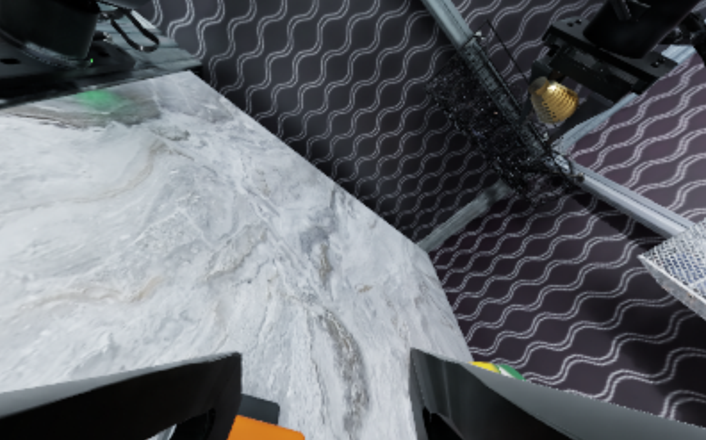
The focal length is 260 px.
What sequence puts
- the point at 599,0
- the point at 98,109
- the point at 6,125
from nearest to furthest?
the point at 6,125
the point at 98,109
the point at 599,0

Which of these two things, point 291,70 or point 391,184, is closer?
point 291,70

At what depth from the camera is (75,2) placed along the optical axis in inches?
9.38

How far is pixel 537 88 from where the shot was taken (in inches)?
10.41

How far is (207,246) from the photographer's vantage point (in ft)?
0.853

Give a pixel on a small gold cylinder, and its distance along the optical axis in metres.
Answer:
[553,109], 0.271 metres

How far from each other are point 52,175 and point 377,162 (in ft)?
1.861

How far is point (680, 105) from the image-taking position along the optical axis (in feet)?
1.746

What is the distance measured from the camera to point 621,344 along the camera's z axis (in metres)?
0.417

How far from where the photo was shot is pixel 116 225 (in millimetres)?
213

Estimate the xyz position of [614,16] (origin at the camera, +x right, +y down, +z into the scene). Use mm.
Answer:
(218, -170, 222)

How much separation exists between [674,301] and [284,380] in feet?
1.865

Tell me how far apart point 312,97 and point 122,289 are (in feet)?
1.678

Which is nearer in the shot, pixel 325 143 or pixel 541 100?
pixel 541 100

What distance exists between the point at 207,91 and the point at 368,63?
1.040 feet

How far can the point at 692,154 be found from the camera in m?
0.480

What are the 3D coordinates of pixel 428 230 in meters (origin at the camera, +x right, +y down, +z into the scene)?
(0.232, 0.032, 0.820)

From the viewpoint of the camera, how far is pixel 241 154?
0.416m
